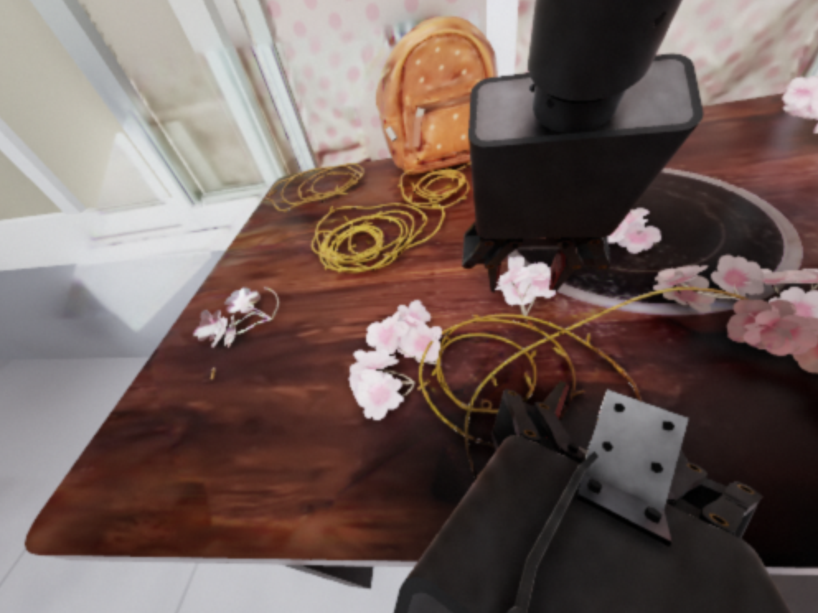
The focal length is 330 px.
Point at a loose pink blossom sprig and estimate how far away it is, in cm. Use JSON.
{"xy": [239, 297], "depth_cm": 40.7}
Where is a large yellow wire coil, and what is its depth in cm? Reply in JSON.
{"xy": [355, 229], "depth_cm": 50.0}
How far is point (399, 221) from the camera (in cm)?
52.0
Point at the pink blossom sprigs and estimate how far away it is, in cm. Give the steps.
Pixel: (535, 279)
Edges: (506, 299), (545, 264)
Size in the image = sqrt((545 - 506)^2 + (299 - 264)^2) = 52 px
True size: about 5.3 cm
Depth = focal length * true size / size in the image = 330 * 5.3 / 52 = 33.6 cm
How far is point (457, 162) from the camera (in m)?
0.60
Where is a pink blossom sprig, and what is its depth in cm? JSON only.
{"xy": [371, 366], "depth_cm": 30.4}
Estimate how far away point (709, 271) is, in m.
0.34
